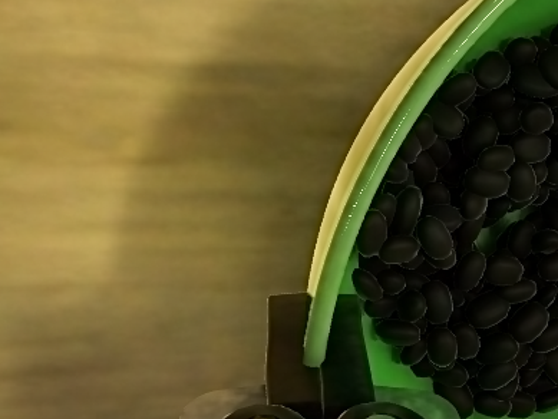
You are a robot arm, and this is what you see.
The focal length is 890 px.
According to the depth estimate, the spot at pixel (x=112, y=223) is 18.6 centimetres from the camera.
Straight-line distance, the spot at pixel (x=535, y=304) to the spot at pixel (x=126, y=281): 9.1 centimetres.
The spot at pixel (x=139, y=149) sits 18.3 centimetres from the camera.
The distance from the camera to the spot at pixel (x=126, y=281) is 19.1 centimetres.
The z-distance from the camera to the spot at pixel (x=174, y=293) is 19.5 centimetres.
